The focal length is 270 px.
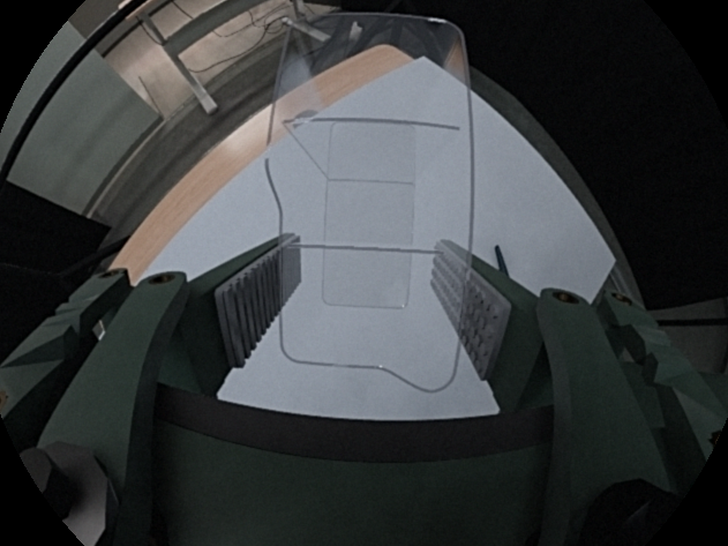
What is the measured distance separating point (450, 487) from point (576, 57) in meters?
1.348

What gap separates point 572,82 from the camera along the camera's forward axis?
69.0cm

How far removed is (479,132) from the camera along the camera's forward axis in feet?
1.140

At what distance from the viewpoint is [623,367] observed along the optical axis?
1.086 feet

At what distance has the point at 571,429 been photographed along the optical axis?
15mm

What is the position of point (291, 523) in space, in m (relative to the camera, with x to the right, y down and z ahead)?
(-0.005, 0.017, 0.012)

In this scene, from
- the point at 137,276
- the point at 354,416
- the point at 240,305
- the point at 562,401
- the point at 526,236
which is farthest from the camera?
the point at 137,276

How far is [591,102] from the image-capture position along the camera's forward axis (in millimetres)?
684

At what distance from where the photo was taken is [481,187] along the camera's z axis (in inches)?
13.20

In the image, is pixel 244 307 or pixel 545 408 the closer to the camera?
pixel 545 408

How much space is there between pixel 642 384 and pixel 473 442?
1.858 ft

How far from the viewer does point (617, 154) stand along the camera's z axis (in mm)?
711

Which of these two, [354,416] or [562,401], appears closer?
[562,401]

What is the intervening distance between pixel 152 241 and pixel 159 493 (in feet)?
1.605

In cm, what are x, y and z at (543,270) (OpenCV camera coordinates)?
(25.2, -0.3, 31.8)

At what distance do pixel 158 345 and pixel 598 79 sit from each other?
1356 mm

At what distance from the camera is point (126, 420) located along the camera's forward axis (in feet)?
0.043

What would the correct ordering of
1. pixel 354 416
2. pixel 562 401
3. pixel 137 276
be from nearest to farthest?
pixel 562 401 < pixel 354 416 < pixel 137 276

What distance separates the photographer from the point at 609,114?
0.631 meters

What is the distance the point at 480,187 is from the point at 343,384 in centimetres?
31.6

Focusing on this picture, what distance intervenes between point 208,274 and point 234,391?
1.056 ft

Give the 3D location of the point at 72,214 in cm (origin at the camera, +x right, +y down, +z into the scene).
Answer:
(-141.0, -28.5, 72.1)

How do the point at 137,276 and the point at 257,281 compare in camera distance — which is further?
the point at 137,276
